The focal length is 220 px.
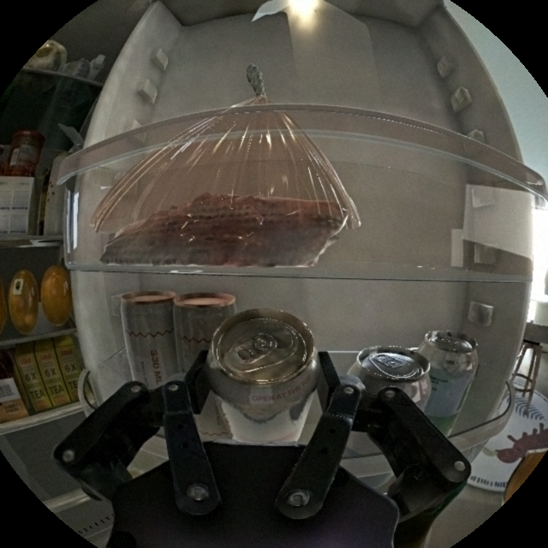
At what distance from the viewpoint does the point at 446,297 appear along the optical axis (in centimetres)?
19.8

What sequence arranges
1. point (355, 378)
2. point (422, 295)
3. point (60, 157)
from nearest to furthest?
point (355, 378) < point (422, 295) < point (60, 157)

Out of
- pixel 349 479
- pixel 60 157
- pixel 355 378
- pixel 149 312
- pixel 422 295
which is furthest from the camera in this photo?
pixel 60 157

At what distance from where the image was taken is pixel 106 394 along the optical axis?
15.6 centimetres

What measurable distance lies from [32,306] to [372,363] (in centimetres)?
49.5

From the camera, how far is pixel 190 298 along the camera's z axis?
202 mm

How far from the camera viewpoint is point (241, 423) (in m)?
0.104

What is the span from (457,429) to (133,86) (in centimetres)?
54.1

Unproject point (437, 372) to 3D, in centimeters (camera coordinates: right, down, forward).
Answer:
(13.4, 8.0, 13.7)

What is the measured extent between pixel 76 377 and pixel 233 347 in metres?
0.505

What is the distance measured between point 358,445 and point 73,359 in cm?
53.9

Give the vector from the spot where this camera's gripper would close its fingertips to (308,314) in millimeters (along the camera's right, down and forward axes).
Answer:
(40, -16, 77)

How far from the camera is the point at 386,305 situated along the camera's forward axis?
20.7 cm

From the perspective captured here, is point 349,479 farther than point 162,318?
No

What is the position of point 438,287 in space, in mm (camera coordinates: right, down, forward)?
(179, 14, 198)

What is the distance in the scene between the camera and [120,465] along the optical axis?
44 mm

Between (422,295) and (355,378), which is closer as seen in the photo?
(355,378)

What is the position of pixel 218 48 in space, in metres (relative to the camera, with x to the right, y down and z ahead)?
(-0.073, -0.300, 0.183)

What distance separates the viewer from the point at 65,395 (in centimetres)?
28.9

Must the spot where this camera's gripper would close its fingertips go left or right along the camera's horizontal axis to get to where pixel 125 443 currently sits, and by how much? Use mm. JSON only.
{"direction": "left", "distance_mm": 56}

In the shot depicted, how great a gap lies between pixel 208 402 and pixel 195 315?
0.081 metres

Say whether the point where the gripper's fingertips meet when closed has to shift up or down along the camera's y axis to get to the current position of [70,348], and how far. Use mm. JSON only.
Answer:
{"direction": "down", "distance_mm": 104}

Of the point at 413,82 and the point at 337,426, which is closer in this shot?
the point at 337,426

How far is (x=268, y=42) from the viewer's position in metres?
0.177

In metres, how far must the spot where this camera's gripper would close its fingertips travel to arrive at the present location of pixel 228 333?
0.034

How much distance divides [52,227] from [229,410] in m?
0.431

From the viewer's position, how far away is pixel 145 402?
3.11 inches
